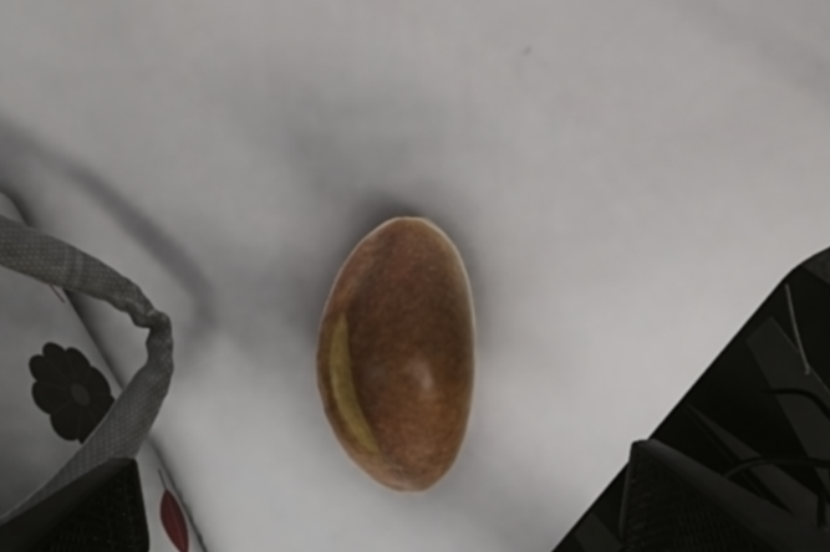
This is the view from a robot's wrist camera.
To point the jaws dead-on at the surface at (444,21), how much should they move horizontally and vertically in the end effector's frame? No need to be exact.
Just 1 in to the right and 5 in up.
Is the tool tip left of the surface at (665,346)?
Yes
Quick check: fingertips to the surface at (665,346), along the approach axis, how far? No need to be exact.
Roughly 5 in.
